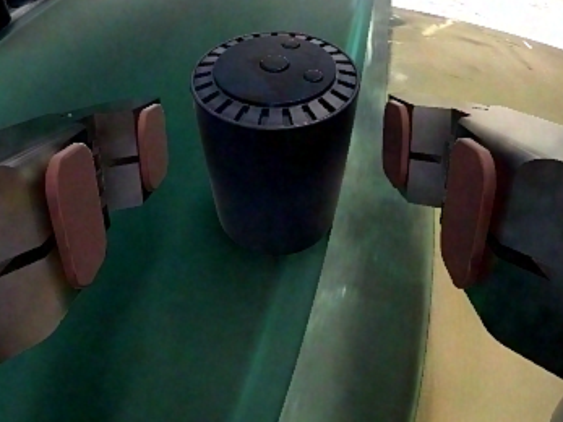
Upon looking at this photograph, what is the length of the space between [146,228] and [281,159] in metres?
0.097

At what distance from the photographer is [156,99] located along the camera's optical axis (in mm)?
135

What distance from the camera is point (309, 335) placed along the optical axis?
0.462 ft

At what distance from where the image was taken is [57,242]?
2.44 inches

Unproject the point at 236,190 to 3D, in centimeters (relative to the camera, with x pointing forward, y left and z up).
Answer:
(13.5, 1.7, 0.7)

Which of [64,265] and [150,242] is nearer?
[64,265]

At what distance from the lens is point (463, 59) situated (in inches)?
9.90

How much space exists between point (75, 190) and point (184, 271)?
105mm

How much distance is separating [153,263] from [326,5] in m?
0.299

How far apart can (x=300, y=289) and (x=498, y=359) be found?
0.307 ft

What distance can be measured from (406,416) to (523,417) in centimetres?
5.2

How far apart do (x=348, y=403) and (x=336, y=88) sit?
114mm

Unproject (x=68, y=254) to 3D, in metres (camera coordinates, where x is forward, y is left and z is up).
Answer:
(0.063, 0.041, -0.010)

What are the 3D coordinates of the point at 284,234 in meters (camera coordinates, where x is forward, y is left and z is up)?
(0.155, -0.001, -0.010)

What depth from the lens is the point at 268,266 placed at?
170 millimetres

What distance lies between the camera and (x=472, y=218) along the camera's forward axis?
64mm

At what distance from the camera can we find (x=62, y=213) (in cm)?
6.1

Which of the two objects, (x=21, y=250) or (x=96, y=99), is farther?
(x=96, y=99)

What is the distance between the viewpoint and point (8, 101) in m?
0.242

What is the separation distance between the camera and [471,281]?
0.217 feet

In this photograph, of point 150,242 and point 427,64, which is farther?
point 427,64

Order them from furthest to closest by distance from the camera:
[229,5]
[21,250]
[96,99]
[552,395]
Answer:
[229,5] > [96,99] > [552,395] > [21,250]

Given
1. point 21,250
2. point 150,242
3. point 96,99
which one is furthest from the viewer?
point 96,99
